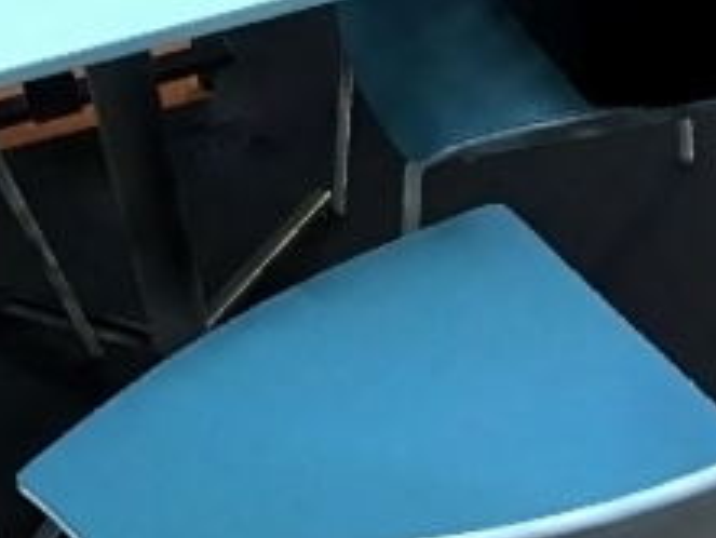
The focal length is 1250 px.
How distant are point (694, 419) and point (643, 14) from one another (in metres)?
0.366

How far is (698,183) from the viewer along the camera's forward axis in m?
1.824

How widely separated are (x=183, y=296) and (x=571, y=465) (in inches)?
26.87

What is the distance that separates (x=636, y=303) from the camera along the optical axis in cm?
166.2

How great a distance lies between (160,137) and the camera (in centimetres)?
132.7

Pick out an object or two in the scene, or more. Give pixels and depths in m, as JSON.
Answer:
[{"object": "chair", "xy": [322, 455], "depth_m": 0.898}]

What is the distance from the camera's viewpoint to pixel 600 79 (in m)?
1.139

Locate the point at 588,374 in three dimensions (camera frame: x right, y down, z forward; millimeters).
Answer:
(165, 77, 943)

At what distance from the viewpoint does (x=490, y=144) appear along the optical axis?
120.3cm

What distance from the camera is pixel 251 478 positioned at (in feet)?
2.896

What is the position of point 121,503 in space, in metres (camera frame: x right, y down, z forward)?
(-0.166, 0.166, 0.865)

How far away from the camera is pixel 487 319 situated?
0.983 metres

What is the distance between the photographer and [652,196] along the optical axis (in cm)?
181.1
